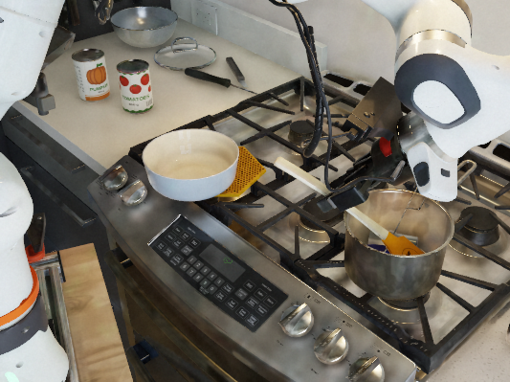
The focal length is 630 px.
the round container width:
0.182 m
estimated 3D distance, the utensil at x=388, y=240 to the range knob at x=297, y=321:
0.190 m
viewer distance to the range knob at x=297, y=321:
0.957 m
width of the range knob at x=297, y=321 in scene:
0.053 m
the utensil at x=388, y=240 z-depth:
0.990 m
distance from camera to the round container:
1.230 m
